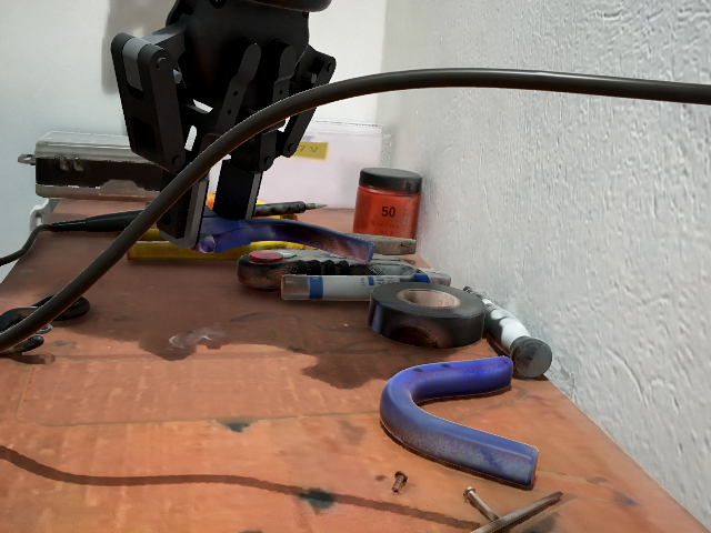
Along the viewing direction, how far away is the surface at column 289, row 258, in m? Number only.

0.524

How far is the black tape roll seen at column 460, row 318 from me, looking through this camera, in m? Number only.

0.445

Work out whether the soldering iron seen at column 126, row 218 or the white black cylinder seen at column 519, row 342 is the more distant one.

soldering iron

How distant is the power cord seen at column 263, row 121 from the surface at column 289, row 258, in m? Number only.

0.301

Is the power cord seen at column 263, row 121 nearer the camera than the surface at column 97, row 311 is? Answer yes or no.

yes

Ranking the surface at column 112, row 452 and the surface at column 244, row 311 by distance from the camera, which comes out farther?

surface at column 244, row 311

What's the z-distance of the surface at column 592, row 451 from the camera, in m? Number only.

0.343

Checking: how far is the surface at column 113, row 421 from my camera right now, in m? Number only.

0.328

